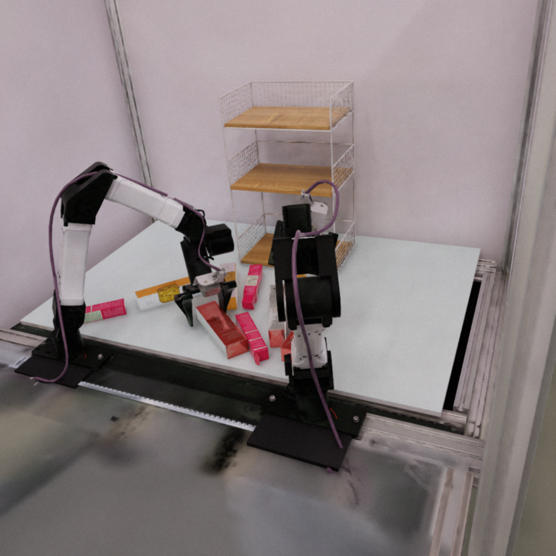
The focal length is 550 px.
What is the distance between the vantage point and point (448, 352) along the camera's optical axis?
1.225 meters

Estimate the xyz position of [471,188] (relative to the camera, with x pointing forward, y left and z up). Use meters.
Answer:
(1.547, -0.538, 0.251)

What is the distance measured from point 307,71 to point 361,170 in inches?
12.60

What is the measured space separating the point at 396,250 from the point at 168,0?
99.9 cm

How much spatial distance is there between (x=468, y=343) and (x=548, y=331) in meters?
0.830

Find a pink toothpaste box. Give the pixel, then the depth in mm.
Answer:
(260, 349), 1242 mm

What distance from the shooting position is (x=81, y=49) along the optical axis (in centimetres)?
162.6

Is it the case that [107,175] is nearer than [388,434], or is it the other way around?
[388,434]

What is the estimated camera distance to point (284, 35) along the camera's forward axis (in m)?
1.545

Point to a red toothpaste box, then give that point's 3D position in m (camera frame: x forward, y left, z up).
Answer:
(218,324), at (1.326, 0.143, -0.112)

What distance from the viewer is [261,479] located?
37.94 inches

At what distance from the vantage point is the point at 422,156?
1557mm

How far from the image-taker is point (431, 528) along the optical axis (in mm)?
857

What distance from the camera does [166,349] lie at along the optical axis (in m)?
1.323

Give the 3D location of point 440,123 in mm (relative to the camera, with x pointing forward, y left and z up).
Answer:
(1494, -438, 416)

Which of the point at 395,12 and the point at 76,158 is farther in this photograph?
the point at 76,158

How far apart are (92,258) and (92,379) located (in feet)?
2.145

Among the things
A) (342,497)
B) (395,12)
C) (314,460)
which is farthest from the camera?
(395,12)

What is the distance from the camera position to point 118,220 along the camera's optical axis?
188.4 cm
